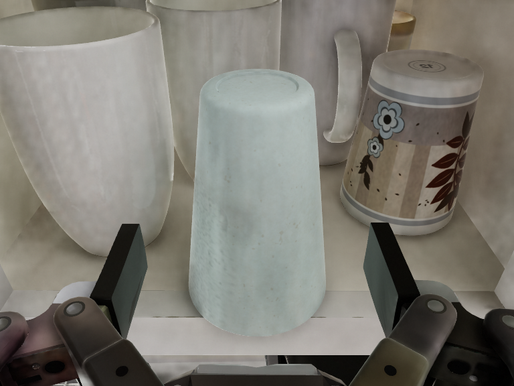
Prompt: how far forward along the gripper's pointing direction is the pale teal cup at <261, 245> relative to the finger tips
Response: 22 millimetres

Prompt: how far forward along the gripper's pointing direction is the white cup at <104, 145> relative to the finger tips
Response: 62 millimetres

Prompt: how far forward along the gripper's pointing direction is the surface at <16, 169> relative to the finger tips
Response: 129 millimetres

Prompt: how far forward along the gripper's pointing direction is the surface at <5, 183> relative to the finger tips
Response: 113 millimetres

Prompt: how far forward along the gripper's pointing direction is the surface at <508, 183> relative to the finger tips
Response: 97 millimetres

